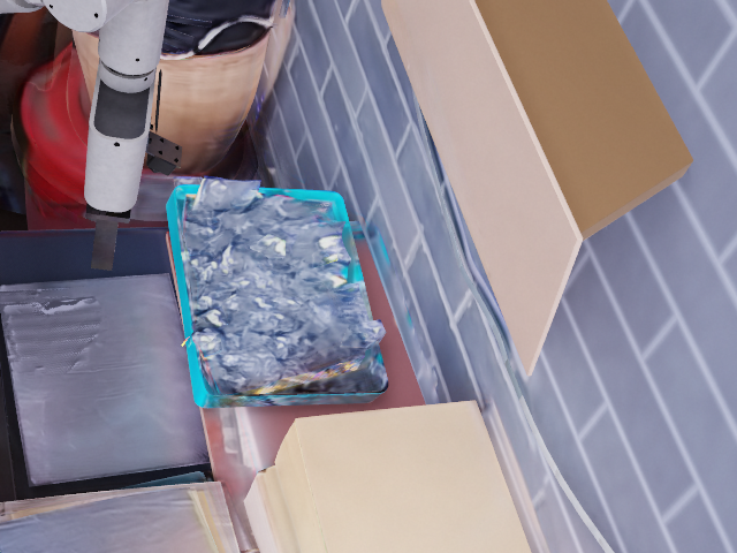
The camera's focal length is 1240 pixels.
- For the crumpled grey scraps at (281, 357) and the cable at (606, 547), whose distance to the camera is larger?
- The crumpled grey scraps.
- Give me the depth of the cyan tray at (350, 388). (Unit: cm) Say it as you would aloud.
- One hundred forty centimetres.
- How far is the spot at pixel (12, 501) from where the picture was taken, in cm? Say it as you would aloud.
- One hundred twenty centimetres.
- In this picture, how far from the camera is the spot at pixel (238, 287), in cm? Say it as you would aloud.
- One hundred forty centimetres.
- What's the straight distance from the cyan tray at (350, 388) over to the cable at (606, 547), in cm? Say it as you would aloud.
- Forty-one centimetres.
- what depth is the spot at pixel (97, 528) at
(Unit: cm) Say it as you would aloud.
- One hundred twenty centimetres.
